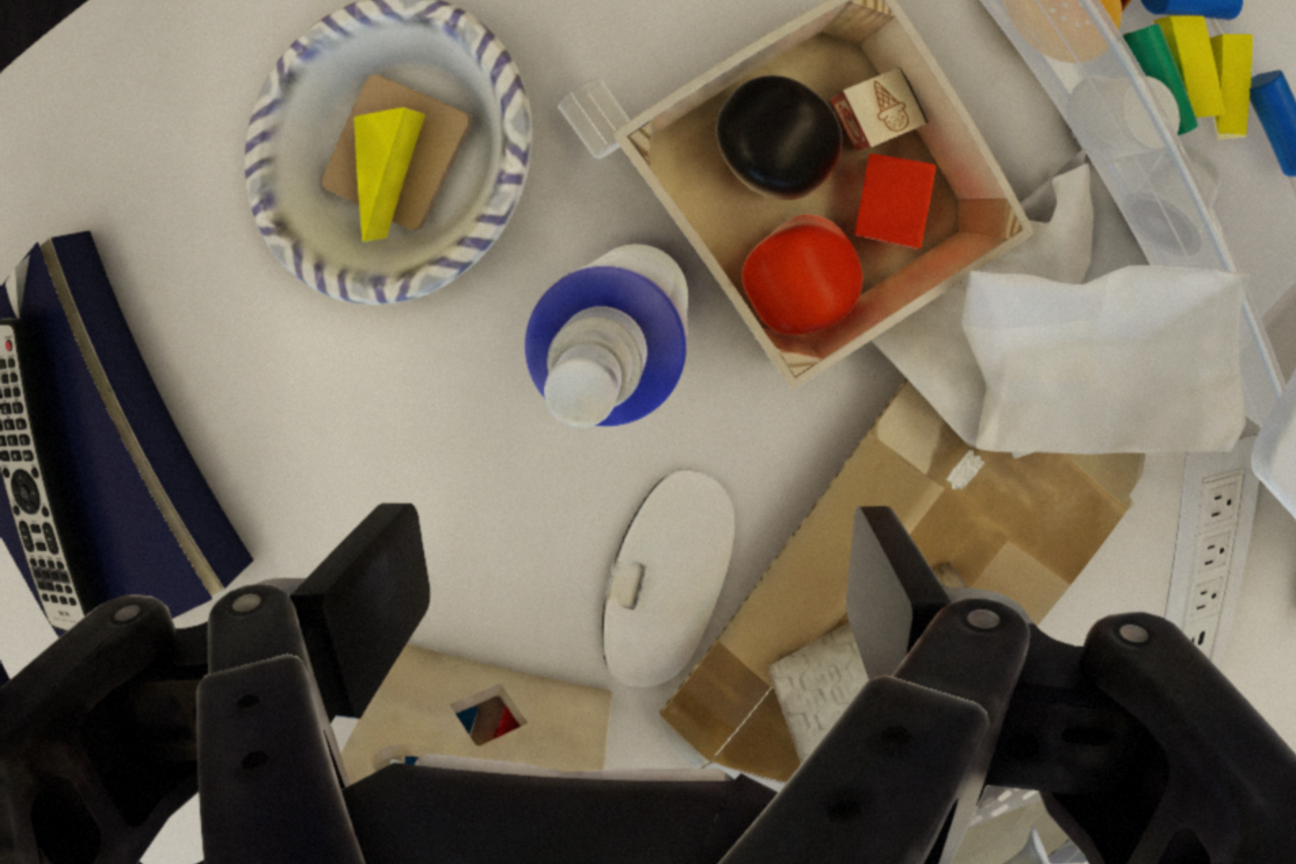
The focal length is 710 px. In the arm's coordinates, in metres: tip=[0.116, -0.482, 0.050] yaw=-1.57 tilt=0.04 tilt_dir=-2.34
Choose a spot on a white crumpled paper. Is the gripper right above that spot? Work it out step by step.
White crumpled paper: at (1157, 396)
Spot straight below the gripper: (649, 403)
Offset right in the picture ~ 0.201 m
Offset up in the picture ~ 0.000 m
Picture right, in the arm's axes = (cos(yaw), sin(yaw)) = (cos(-1.57), sin(-1.57)) = (0.001, -1.000)
Picture up, in the arm's axes = (-sin(yaw), cos(yaw)) = (1.000, 0.001)
Move = offset right * picture right + offset up * picture up = 0.201 * (0.001, -1.000) + 0.000 * (1.000, 0.001) = (0.000, -0.201) m
Target = tip + move = (0.116, -0.482) + (0.000, -0.201) = (0.116, -0.683) m
Distance to move = sqrt(0.000**2 + (-0.201)**2) = 0.201 m
Lined up (within 0.02 m)? 0.201 >= 0.02, so no
